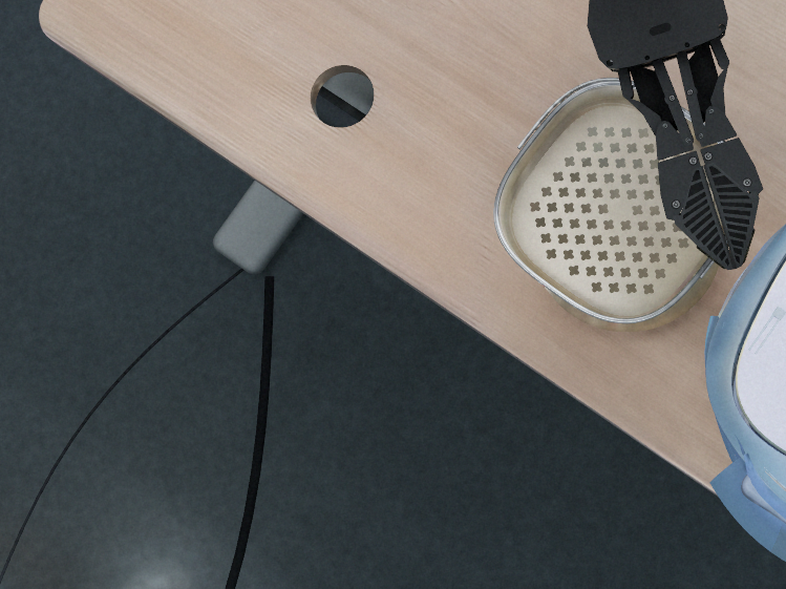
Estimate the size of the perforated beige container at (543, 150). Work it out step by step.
Real span: about 14.6 cm
Opposite edges: (543, 120), (643, 321)
Span in the image = sqrt((643 - 543)^2 + (321 - 120)^2) = 225 px
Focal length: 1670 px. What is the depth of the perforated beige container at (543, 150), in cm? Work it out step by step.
Distance from the camera = focal length * real span / span in the image = 1670 * 14.6 / 225 = 108.4 cm
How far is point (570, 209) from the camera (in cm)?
120.1
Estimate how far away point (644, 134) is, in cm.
117.1
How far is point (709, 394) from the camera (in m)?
0.923
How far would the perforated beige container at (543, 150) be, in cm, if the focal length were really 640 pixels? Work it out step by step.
Distance from the camera = focal length * real span / span in the image = 640 * 14.6 / 225 = 41.5 cm
